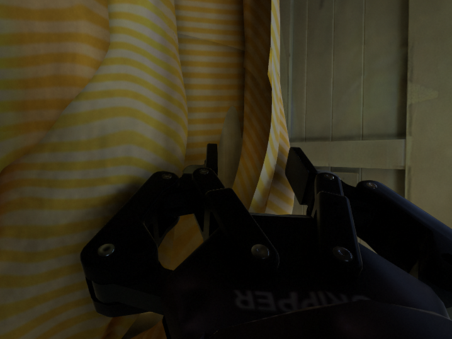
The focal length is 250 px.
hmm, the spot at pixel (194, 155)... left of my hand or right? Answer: left
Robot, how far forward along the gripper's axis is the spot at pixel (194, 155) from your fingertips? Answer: 23 mm
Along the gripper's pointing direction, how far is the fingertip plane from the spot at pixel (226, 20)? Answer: 65 mm
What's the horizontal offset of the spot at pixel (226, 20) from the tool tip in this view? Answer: left: 18 mm
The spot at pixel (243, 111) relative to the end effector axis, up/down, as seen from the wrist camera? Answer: up: 19 mm
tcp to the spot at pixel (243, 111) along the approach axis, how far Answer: 44 mm
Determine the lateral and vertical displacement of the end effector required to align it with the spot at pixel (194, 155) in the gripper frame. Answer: left: 42 mm / down: 11 mm
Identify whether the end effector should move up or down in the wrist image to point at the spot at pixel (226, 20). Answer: up
